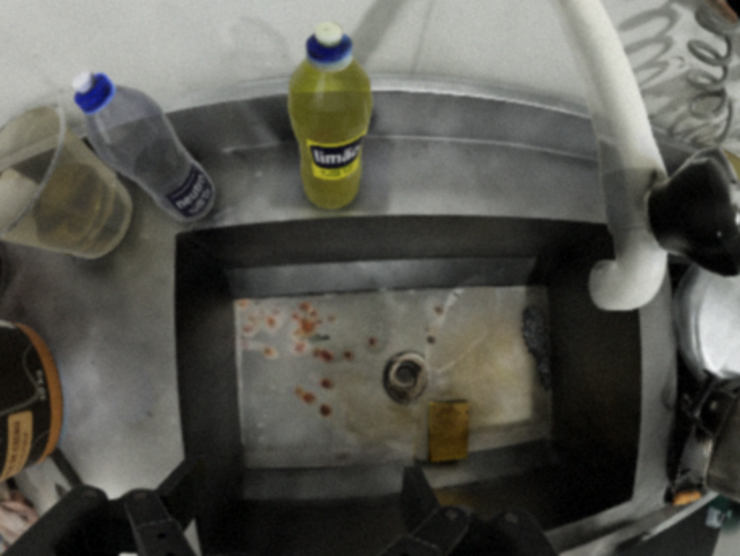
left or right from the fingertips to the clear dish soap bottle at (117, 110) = left
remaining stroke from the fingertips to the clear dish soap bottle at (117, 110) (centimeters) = 3.8
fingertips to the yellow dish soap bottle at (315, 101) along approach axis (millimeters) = 53
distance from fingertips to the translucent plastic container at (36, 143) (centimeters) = 41.3
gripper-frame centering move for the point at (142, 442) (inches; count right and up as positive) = [-8.0, -3.2]
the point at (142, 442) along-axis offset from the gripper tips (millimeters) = 192
